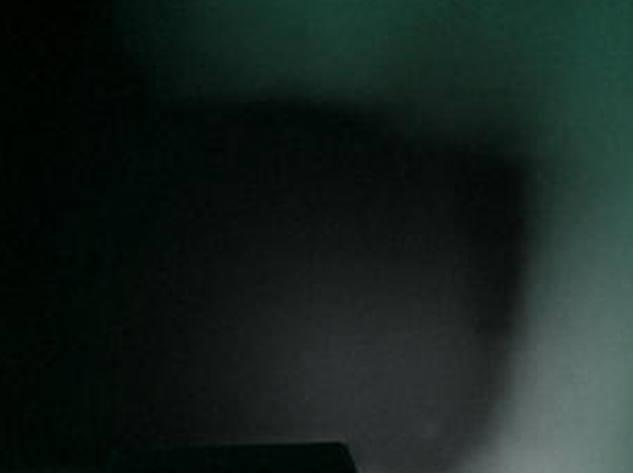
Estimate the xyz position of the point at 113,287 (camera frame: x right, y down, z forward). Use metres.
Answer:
(-0.033, 0.008, 0.147)

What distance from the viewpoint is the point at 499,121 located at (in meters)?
0.151

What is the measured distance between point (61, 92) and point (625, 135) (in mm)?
89

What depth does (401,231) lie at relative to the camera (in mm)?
152

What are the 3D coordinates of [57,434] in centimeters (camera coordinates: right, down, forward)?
(-4.3, 3.3, 14.9)

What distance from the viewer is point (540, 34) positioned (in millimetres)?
150

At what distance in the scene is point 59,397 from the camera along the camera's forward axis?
0.148 meters

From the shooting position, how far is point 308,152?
0.487 ft

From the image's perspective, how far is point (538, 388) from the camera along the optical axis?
0.157m

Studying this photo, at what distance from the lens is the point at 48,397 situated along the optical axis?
0.486 feet

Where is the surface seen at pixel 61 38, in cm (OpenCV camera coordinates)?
(-4.0, -3.1, 14.2)

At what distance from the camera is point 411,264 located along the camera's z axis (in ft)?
0.500

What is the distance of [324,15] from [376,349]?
5.4cm

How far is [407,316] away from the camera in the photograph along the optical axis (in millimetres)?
153

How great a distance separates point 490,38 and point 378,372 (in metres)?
0.056
